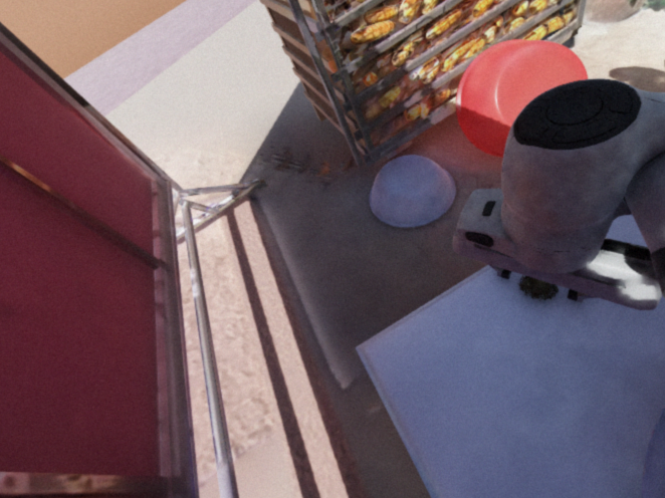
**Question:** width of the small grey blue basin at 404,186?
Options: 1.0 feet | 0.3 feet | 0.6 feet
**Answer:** 1.0 feet

